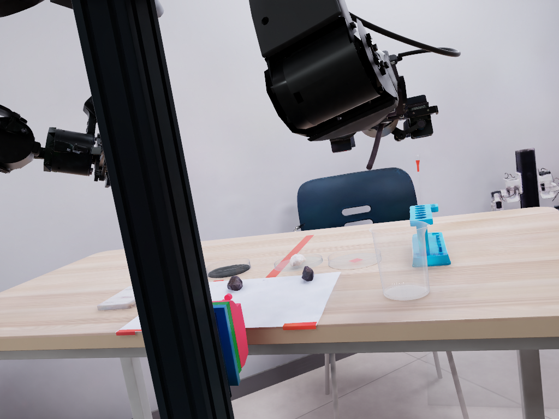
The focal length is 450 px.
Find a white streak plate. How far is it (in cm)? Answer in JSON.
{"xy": [127, 297], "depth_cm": 79.3}
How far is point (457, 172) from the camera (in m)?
2.237
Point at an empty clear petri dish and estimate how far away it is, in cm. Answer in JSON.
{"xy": [346, 263], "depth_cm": 77.4}
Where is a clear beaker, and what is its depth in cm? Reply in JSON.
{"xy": [402, 263], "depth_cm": 58.7}
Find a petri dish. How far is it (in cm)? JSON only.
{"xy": [237, 265], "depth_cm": 91.7}
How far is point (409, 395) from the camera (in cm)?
167.4
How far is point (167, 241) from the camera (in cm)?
46.4
